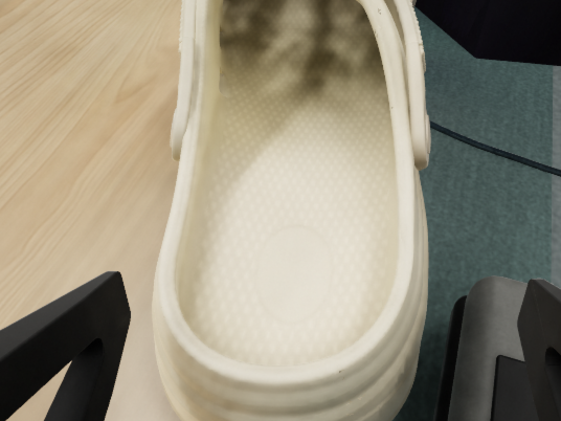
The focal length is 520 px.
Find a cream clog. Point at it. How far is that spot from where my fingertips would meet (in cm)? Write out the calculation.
Where the fingertips would meet: at (323, 296), depth ≈ 11.7 cm
Cream clog: at (249, 317), depth ≈ 15.5 cm
Ahead = object depth - fingertip depth = 15.5 - 11.7 = 3.8 cm
Right of the fingertips ≈ -2.1 cm
Down from the fingertips ≈ 1.3 cm
Distance = √(ahead² + right² + down²) = √(3.8² + (-2.1)² + 1.3²) = 4.5 cm
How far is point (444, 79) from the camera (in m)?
1.33
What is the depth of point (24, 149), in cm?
24.6
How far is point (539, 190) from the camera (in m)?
1.08
